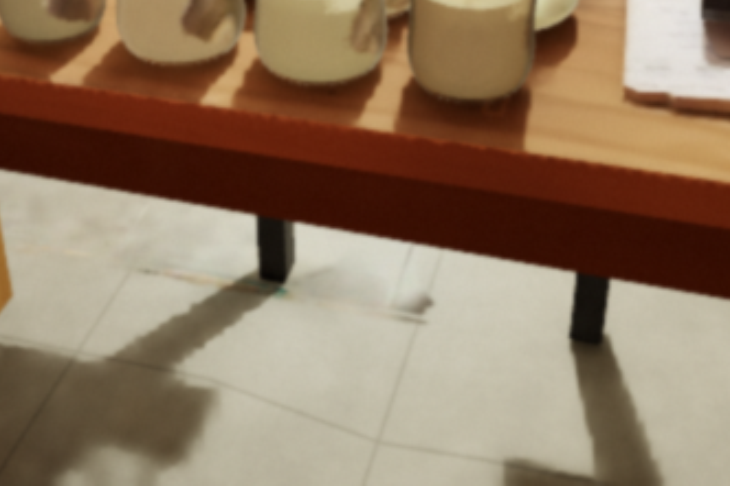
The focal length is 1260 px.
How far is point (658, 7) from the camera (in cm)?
79.0
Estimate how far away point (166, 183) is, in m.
0.837
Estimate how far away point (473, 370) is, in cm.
166.1
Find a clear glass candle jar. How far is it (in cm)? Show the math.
Position in the image: (491, 31)
Edges: (409, 15), (533, 15)
Size in pixels = 533 - 409 = 124 px
Actual size ≈ 6.8 cm
Depth = focal length × actual size / size in pixels = 1260 × 6.8 / 124 = 69.1 cm
